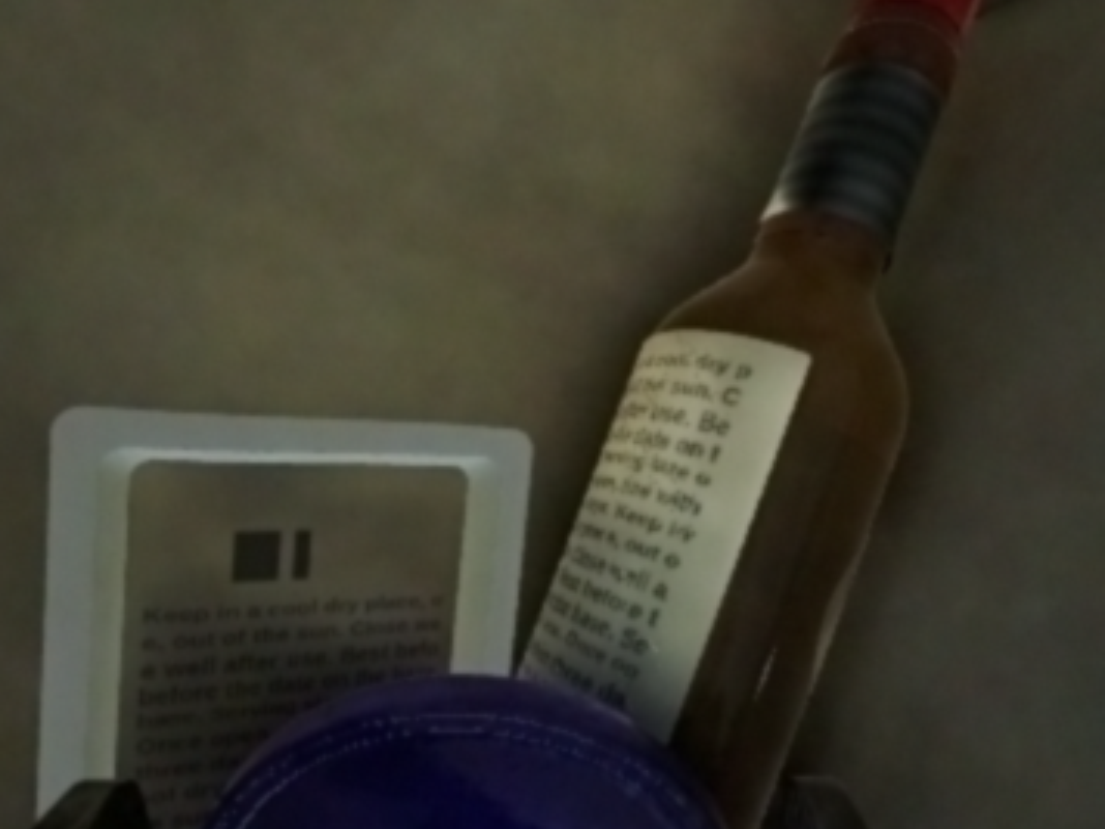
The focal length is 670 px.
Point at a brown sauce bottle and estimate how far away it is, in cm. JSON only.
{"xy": [752, 572], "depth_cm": 10.4}
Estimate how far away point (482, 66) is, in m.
0.123
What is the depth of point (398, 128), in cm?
11.9
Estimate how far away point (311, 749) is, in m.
0.092
